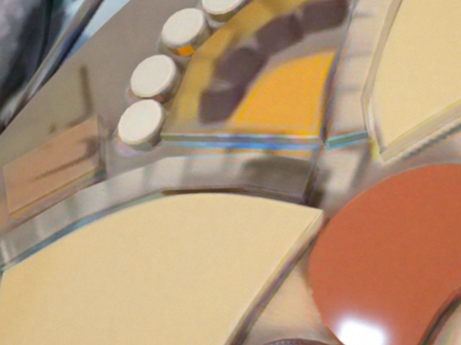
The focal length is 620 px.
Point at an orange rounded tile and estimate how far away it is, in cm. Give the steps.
Location: (384, 321)
Edge pixels: (352, 199), (458, 299)
Apparent size = √((458 - 352)² + (299 - 199)²) = 146 px
Physical size ≈ 3.0 cm
Distance = focal length · physical size / apparent size = 620 · 3.0 / 146 = 12.7 cm
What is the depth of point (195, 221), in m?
0.141
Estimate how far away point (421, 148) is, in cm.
13.3
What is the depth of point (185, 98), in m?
0.158
